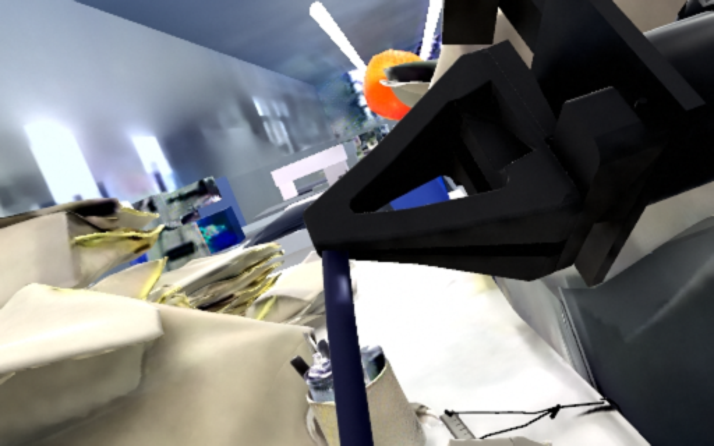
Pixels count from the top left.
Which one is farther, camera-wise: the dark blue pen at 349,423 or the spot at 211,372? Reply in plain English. For the dark blue pen at 349,423 versus the spot at 211,372, the deeper object is the spot at 211,372.
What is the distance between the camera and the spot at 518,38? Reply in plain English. The camera's distance to the spot at 518,38 comes out to 21.4 in.
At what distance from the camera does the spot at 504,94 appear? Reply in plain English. Relative to the camera, the spot at 504,94 sits at a depth of 7.7 in.
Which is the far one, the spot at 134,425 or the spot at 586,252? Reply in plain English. Comparing the spot at 134,425 with the spot at 586,252, the object at greater depth is the spot at 134,425.
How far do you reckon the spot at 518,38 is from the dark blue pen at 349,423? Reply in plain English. In the real scene, the spot at 518,38 and the dark blue pen at 349,423 are separated by 17.8 in, point to point.
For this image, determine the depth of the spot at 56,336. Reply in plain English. Relative to the camera, the spot at 56,336 sits at a depth of 22.4 in.
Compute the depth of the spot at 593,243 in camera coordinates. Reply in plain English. The spot at 593,243 has a depth from the camera of 9.0 in.
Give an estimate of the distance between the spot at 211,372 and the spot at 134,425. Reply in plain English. Measured point to point, the spot at 211,372 and the spot at 134,425 are 3.5 in apart.
